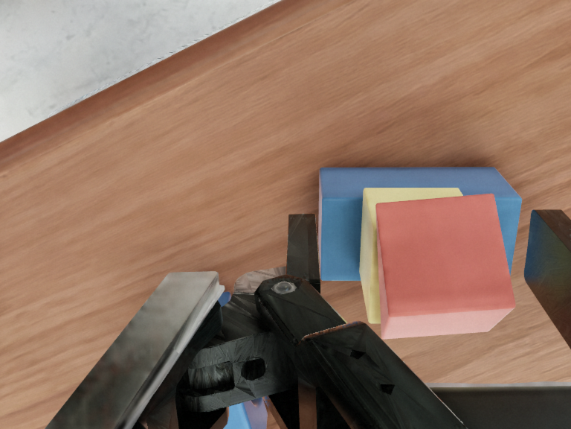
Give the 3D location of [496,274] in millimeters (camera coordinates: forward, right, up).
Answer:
(143, 49, -14)

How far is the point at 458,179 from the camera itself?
0.649 feet

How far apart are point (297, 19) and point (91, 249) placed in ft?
0.359

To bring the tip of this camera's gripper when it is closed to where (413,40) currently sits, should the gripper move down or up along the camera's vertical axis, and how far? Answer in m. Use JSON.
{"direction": "up", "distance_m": 0.061}

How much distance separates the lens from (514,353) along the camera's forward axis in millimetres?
241

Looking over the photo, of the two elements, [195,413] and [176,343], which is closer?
[176,343]

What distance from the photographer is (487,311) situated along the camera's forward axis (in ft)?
0.467

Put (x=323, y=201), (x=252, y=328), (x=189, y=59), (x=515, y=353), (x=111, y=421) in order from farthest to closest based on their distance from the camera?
(x=515, y=353)
(x=189, y=59)
(x=323, y=201)
(x=252, y=328)
(x=111, y=421)

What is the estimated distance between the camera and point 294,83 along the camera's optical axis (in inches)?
7.89

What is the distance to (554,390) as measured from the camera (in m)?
0.098

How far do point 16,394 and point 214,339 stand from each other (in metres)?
0.175

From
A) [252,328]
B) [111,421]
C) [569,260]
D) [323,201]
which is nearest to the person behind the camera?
[111,421]

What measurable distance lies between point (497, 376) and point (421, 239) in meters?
0.125

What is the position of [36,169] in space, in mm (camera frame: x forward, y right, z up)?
(214, -86, 16)

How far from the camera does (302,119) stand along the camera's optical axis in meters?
0.205

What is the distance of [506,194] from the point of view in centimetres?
18.6

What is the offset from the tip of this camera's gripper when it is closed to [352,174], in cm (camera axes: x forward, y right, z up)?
(3.2, -1.5, 2.0)

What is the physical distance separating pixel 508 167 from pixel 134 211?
0.131 m

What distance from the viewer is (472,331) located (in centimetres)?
16.5

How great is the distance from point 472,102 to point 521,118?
0.69 inches

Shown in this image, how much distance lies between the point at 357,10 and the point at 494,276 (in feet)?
0.311

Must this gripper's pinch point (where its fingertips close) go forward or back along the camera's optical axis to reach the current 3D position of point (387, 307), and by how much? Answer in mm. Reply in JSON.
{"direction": "back", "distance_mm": 29}

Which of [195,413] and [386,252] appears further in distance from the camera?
[386,252]

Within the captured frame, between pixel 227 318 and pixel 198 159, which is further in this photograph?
pixel 198 159

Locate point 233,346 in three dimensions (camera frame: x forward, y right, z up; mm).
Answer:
(117, -10, -25)

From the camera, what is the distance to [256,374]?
0.403 ft

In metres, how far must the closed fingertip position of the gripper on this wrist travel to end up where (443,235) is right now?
0.024
